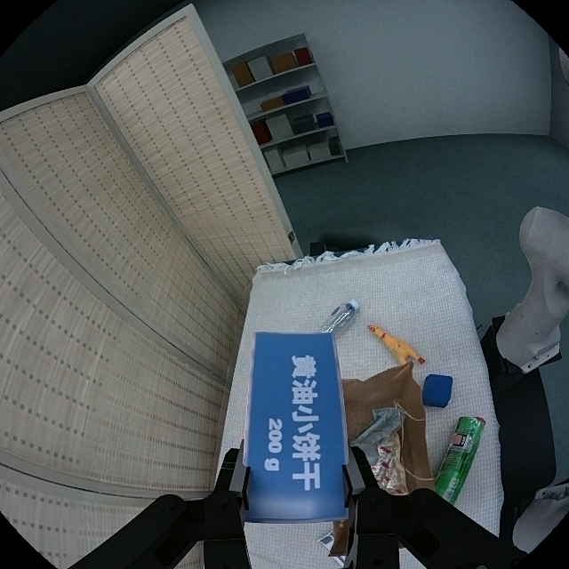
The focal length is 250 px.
Input: distance pixel (391,353) and the blue cube seen at (437,384)
(in meters)
Output: 0.166 meters.
Input: how far between the clear plastic bottle seen at (342,316) and pixel (445,383)
(in meters)
Output: 0.327 meters.
Input: Is the blue cube seen at (437,384) more remote from the camera than the clear plastic bottle seen at (342,316)? True or false?
Output: False.
Input: Could you estimate how much farther pixel (243,412) is from the camera than the cookie box seen at (284,413) in meters?
Output: 0.538 meters.
Input: So how far away from us is pixel (293,308) in this picture in meters?
Output: 0.822 meters.
Input: What distance is there between the orange toy seen at (397,348) and pixel (392,492) in meters?
Output: 0.353 meters.
Input: Say the depth of the orange toy seen at (397,348). (in meters)
Output: 0.575 meters.
Input: How far off is the green chip can seen at (461,454) from whoever took this picture in meters?
Output: 0.333 meters.
